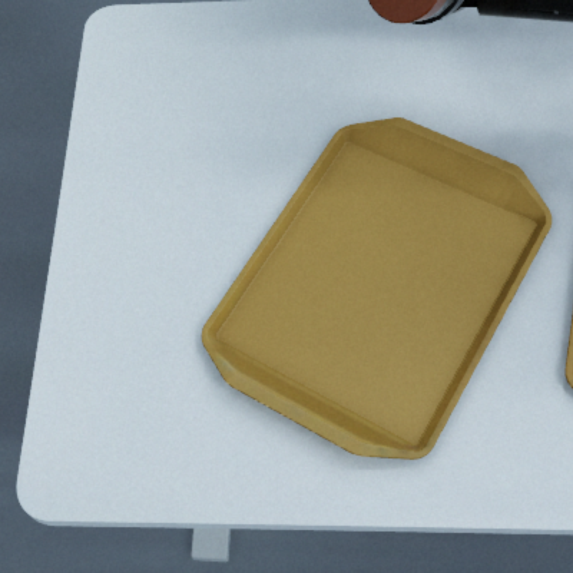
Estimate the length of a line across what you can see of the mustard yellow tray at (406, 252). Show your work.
Actual size ≈ 31.2 cm
Edges: (273, 223), (491, 340)
Size in pixels = √((491 - 273)² + (340 - 223)²) = 247 px
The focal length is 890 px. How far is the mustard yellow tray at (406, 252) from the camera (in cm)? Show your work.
Depth = focal length · actual size / size in pixels = 890 · 31.2 / 247 = 112.4 cm
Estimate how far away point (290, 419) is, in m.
1.022
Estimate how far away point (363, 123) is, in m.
1.218
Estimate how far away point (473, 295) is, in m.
1.104
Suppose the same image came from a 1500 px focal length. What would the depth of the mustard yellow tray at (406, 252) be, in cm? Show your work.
Depth = focal length · actual size / size in pixels = 1500 · 31.2 / 247 = 189.5 cm
